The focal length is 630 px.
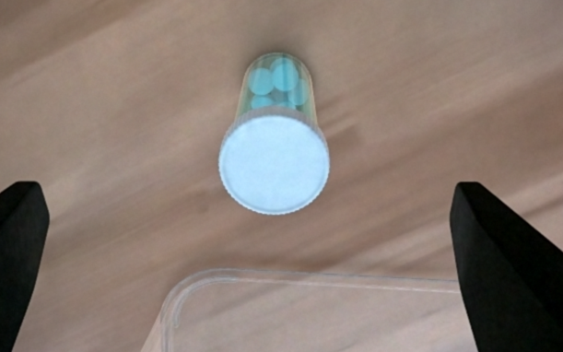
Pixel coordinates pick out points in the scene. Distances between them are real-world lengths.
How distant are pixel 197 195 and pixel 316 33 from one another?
0.070 meters

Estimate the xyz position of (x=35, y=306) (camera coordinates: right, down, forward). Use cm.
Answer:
(-9.5, 5.0, 24.3)

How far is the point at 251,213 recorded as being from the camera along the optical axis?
224 millimetres

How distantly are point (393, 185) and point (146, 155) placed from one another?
0.086 metres

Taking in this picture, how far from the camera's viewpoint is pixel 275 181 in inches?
5.86

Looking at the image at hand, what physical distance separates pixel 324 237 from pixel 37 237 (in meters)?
0.126

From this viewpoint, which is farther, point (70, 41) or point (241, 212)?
point (241, 212)

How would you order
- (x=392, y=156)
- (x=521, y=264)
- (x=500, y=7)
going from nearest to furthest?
(x=521, y=264) → (x=500, y=7) → (x=392, y=156)

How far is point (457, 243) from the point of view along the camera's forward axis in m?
0.119

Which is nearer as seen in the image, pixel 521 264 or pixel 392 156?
pixel 521 264

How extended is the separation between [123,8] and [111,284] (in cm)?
10.4

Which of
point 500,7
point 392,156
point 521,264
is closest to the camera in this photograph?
point 521,264

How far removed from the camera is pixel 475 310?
0.365 feet

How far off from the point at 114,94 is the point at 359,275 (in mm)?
110

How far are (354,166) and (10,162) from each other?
0.388 ft

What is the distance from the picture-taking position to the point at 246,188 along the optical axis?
15.0 centimetres

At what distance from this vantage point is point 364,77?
20.2cm

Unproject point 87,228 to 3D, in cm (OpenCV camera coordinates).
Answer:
(-7.0, 1.9, 22.7)

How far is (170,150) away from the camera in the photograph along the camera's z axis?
0.701ft

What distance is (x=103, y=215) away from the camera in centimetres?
22.5

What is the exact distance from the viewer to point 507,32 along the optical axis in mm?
195

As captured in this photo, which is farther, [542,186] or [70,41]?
[542,186]

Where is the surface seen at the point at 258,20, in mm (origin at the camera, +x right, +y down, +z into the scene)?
(-7, -48, 194)
